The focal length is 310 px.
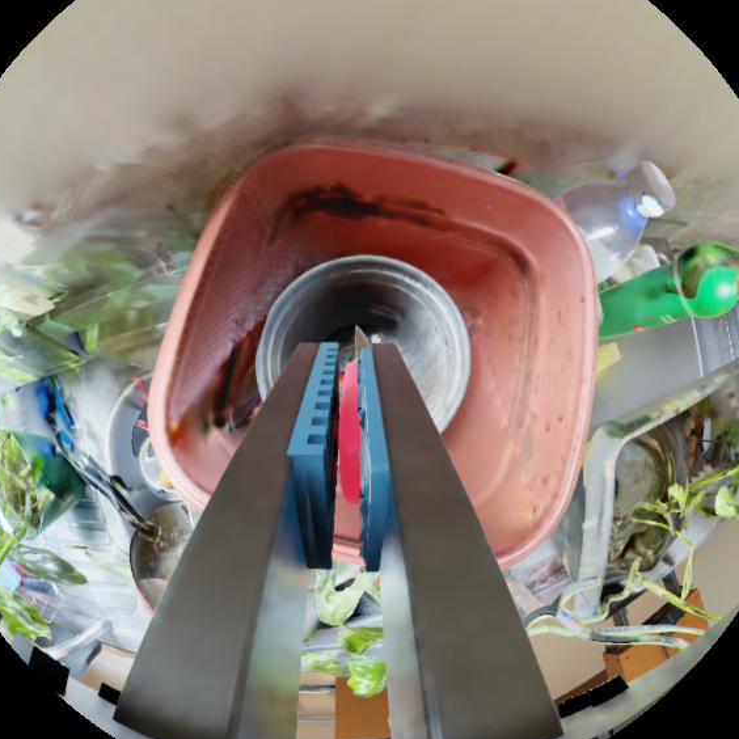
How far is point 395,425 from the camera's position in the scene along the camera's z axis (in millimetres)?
39

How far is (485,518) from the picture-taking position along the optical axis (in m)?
0.16

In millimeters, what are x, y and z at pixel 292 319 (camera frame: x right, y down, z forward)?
(-59, -39, 236)

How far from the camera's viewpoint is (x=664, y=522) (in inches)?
7.32

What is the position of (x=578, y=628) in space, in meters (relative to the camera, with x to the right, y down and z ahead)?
(0.126, 0.157, 0.113)

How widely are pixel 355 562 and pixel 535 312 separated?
0.19m

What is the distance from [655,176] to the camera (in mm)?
100

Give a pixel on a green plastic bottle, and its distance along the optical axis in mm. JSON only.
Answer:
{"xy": [708, 279], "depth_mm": 153}

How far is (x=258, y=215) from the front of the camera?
16.9 cm

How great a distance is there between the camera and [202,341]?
0.15 m

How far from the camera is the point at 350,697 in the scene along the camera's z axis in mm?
356

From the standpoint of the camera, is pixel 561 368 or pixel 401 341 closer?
pixel 561 368

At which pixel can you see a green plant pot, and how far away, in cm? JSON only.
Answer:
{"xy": [32, 471], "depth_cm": 18.8}

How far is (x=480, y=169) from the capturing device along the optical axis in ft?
0.47

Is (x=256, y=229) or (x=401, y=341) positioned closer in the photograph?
(x=256, y=229)

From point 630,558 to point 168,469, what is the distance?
1.304ft

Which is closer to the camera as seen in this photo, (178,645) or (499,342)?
(178,645)

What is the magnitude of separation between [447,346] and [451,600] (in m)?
0.22

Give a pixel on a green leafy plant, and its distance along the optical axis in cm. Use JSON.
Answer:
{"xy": [330, 608], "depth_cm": 24.6}

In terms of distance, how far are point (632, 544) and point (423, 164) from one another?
372mm
